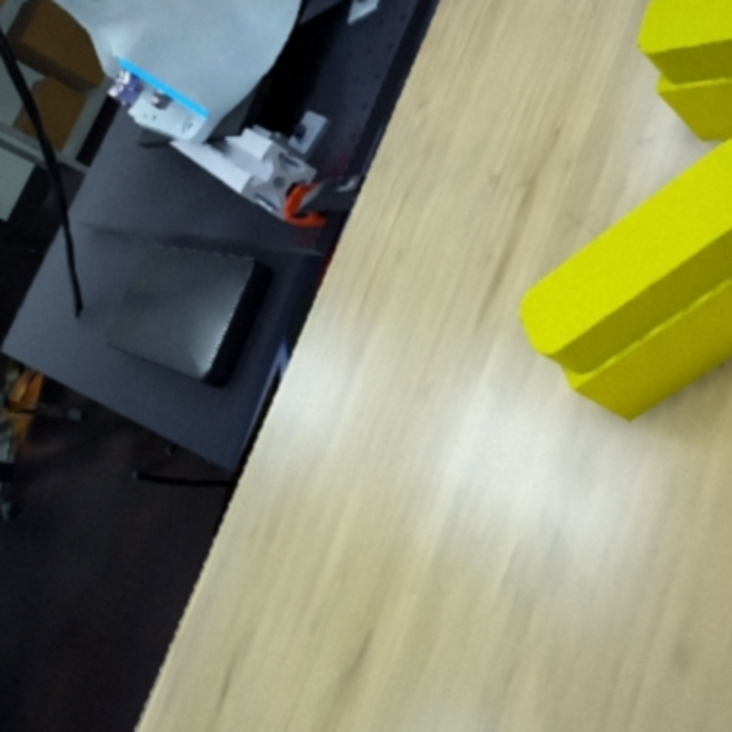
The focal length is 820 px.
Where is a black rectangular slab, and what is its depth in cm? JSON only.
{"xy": [195, 306], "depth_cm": 63.4}
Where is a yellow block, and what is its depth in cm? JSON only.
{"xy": [611, 317], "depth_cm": 25.5}
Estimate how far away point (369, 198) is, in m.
0.477
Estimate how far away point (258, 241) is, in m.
0.620
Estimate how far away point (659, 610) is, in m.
0.265
